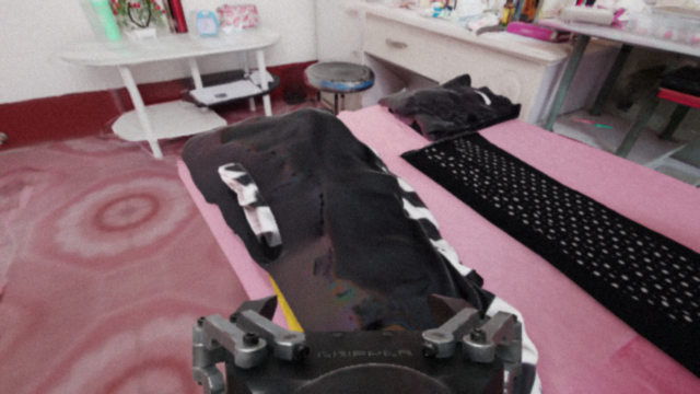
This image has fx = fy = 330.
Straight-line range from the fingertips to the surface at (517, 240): 38.2 centimetres.
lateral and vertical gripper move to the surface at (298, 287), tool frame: Left: 5.2 centimetres, down: 3.0 centimetres.
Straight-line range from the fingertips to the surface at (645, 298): 43.5 centimetres.
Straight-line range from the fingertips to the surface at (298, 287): 13.7 centimetres.
